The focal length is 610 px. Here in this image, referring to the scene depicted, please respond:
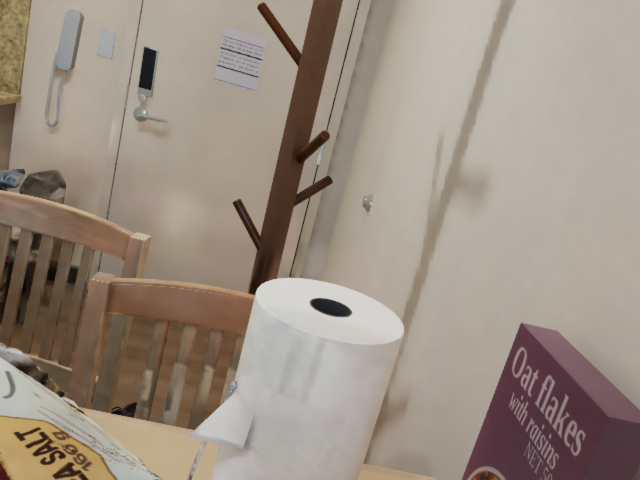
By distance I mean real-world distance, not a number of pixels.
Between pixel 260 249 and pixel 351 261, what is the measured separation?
0.937 metres

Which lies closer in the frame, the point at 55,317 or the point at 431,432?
the point at 431,432

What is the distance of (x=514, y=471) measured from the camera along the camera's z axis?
58.4 centimetres

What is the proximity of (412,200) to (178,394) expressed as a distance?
2.516ft

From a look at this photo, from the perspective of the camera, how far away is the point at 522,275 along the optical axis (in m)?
0.820

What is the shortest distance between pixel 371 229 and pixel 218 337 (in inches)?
40.25

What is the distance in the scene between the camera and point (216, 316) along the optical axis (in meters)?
1.018

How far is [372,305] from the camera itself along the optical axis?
1.984 feet

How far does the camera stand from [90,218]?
122.7 centimetres

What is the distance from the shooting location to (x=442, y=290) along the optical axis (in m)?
1.132

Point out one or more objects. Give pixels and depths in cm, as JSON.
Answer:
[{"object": "coat stand", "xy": [291, 172], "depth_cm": 125.4}, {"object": "chair", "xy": [98, 233], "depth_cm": 122.5}, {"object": "paper towel roll", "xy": [311, 329], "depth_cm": 51.1}]

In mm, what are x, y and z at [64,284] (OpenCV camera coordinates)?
(-528, 92, 1252)

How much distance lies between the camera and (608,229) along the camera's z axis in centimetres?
64.5

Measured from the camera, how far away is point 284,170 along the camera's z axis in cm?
125.4

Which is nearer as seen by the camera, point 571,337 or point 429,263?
point 571,337

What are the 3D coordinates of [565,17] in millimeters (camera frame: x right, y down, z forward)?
(350, -317, 874)

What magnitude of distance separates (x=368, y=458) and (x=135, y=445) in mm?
740

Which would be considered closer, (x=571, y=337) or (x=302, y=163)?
(x=571, y=337)
